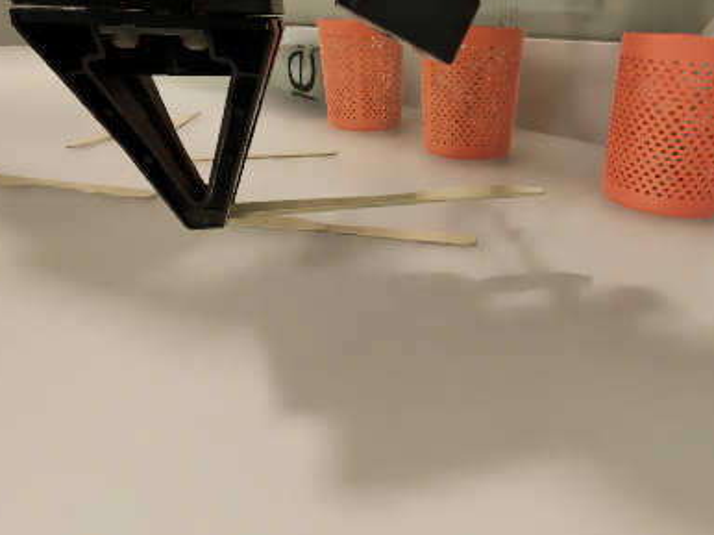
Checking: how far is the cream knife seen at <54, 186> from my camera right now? Approximately 0.364 m
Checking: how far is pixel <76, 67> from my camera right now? Approximately 0.161 m
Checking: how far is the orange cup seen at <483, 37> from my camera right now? Approximately 0.344 m
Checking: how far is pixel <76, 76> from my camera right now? Approximately 0.159 m
